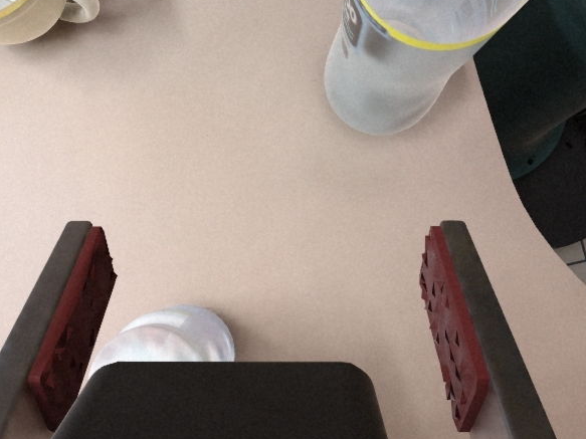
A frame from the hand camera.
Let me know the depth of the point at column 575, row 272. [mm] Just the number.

1102

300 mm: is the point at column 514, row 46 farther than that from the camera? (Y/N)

Y

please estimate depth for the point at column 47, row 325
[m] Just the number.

0.100

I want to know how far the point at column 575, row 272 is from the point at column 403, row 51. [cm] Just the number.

102.1

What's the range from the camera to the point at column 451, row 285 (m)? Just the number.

0.108

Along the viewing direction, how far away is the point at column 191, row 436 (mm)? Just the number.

37

